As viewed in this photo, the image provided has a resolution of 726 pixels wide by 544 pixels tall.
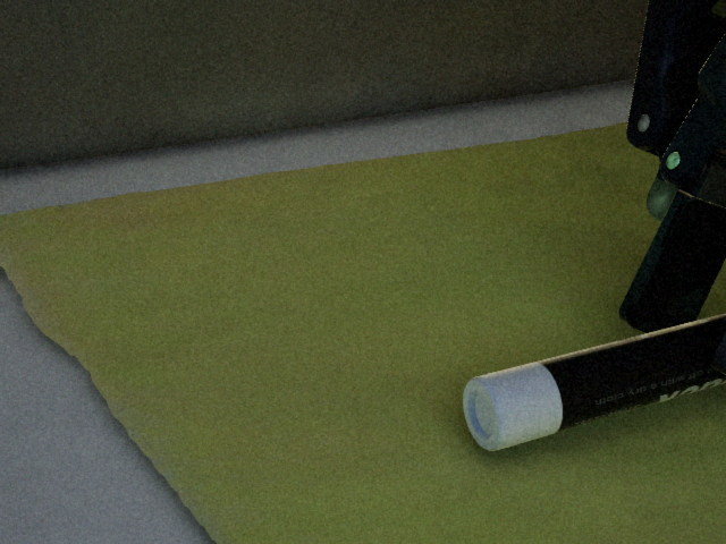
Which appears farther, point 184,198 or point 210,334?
point 184,198

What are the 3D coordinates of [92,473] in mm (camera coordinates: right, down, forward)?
(-67, 50, 433)

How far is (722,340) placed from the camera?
42.9 cm

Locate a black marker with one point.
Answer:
[674,358]

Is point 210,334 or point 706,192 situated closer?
point 706,192

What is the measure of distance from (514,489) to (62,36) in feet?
1.015

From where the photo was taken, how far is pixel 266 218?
0.587m

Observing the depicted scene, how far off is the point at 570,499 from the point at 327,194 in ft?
0.749

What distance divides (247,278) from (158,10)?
16.0 cm

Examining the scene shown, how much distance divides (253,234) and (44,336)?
3.55 inches

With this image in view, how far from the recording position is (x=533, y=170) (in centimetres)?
62.6

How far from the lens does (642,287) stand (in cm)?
45.7

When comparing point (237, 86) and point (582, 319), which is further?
point (237, 86)

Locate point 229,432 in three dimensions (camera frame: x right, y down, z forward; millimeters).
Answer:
(-34, 41, 442)

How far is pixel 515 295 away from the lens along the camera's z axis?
1.704 ft

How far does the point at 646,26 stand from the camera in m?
0.480

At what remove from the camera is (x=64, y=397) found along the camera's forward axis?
0.473 m

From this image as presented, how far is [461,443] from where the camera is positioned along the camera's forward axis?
43.2cm
